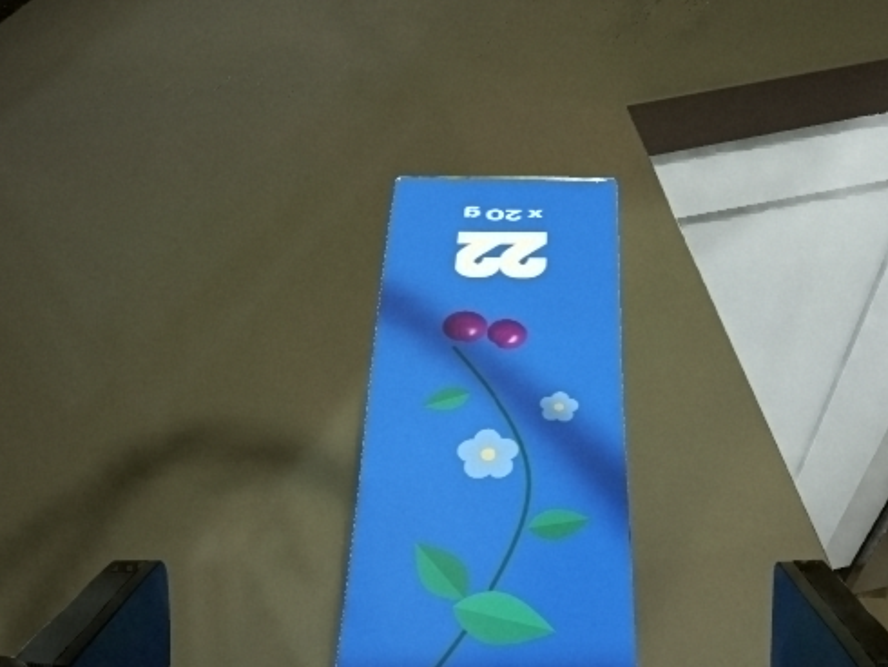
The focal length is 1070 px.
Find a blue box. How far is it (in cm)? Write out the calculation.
Pixel: (448, 593)
Opposite edges: (358, 477), (626, 477)
Size in the image = 626 - 358 = 268 px
Real size ≈ 5.6 cm
Distance from the camera = focal length * real size / size in the image = 1070 * 5.6 / 268 = 22.4 cm
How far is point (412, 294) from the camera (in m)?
0.251
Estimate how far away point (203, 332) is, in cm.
45.8
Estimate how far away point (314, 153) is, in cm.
52.1
